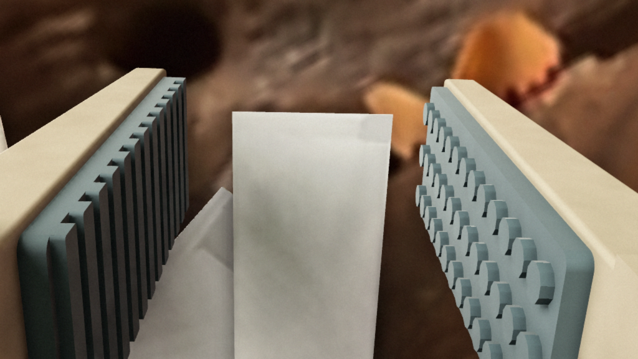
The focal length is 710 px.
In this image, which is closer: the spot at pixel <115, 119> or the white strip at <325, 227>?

The spot at pixel <115, 119>

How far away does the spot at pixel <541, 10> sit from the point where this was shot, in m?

0.110 metres

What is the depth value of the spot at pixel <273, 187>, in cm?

11.0 centimetres

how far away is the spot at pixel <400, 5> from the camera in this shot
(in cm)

10.9 centimetres

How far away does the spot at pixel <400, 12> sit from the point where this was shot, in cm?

11.0 centimetres

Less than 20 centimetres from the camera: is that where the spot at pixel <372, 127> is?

Yep

